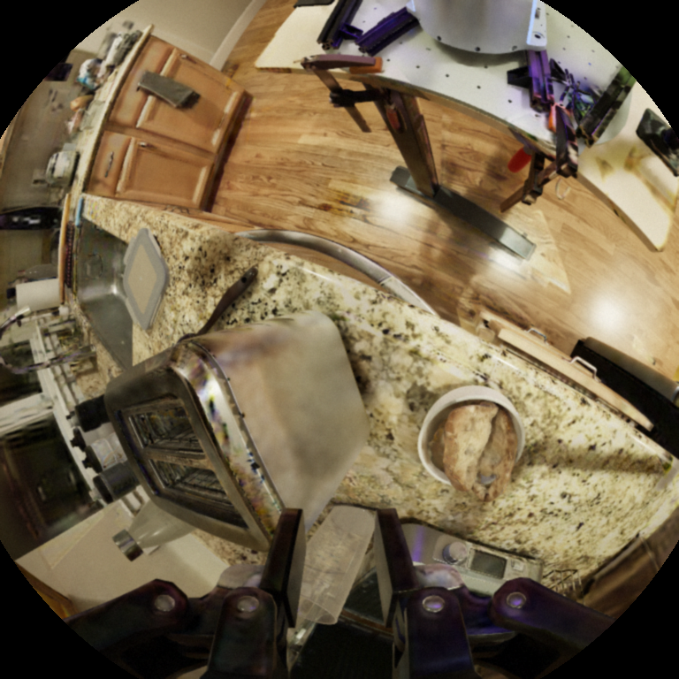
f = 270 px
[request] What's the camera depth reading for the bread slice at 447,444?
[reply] 19.1 centimetres.
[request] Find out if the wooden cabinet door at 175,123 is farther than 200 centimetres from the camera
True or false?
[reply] False.
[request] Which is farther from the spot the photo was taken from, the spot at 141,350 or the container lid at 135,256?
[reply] The spot at 141,350.
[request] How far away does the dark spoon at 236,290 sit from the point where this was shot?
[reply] 34.6 centimetres.
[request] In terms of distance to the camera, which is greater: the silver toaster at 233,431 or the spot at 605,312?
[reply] The spot at 605,312.
